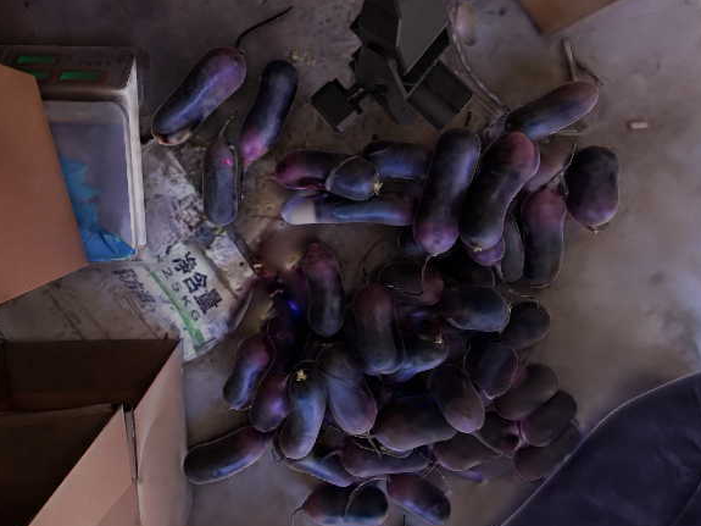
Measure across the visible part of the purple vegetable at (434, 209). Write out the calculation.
True size ≈ 6.2 cm
Edge pixels: (418, 204), (458, 218)
Size in pixels = √((458 − 418)² + (218 − 204)²) = 42 px
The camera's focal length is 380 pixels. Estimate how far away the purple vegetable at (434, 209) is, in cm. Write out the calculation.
Depth = focal length × true size ÷ size in pixels = 380 × 6.2 ÷ 42 = 56.1 cm
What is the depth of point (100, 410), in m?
0.48
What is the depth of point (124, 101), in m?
0.54
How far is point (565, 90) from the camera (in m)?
0.59
